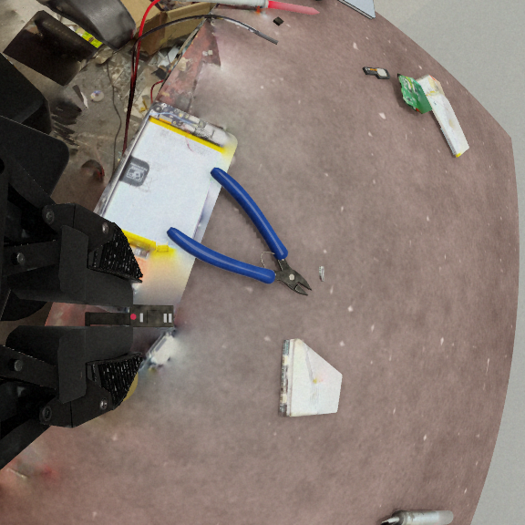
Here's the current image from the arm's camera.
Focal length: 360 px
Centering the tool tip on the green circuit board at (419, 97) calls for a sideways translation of twenty-seven centimetres right.
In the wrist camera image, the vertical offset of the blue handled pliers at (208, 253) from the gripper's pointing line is four centimetres up.
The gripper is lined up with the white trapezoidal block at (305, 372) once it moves ten centimetres right and four centimetres down.
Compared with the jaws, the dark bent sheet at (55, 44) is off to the left.
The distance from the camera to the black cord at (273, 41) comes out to thirty centimetres.
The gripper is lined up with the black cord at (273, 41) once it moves eight centimetres right and twenty-six centimetres up.
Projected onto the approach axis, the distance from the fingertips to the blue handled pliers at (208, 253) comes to five centimetres.
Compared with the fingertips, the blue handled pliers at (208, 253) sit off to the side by four centimetres right.
